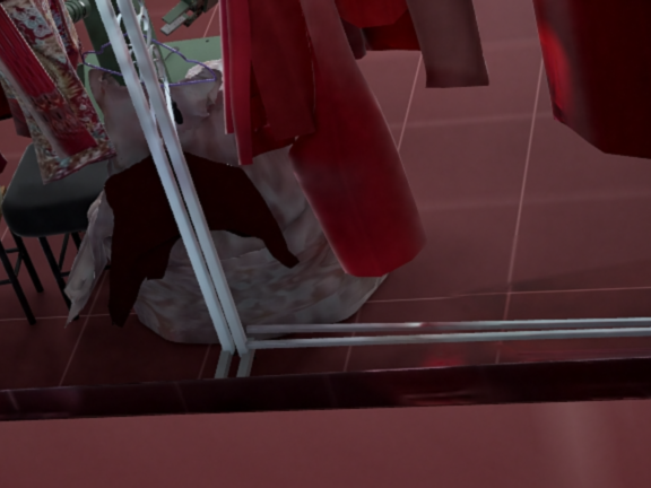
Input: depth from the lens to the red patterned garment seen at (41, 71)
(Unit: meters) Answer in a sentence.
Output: The red patterned garment seen at (41, 71) lies at roughly 3.82 meters from the camera.
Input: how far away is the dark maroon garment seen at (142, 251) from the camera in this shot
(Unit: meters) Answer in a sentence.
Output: The distance between the lens and the dark maroon garment seen at (142, 251) is 4.42 meters.
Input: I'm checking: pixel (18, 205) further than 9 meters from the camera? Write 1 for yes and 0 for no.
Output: 0
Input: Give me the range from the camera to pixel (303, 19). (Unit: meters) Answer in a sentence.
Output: The estimated depth of pixel (303, 19) from the camera is 3.87 meters.
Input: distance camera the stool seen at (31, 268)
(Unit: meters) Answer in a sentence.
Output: The stool seen at (31, 268) sits 4.98 meters from the camera.
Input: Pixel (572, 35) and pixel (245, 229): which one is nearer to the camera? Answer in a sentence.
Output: Measured from the camera, the closer of pixel (572, 35) and pixel (245, 229) is pixel (572, 35).
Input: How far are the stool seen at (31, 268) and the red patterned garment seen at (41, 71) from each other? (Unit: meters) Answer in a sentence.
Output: The straight-line distance between the stool seen at (31, 268) and the red patterned garment seen at (41, 71) is 1.27 meters.
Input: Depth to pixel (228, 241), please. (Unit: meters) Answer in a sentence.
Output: Pixel (228, 241) appears at a camera distance of 4.49 meters.
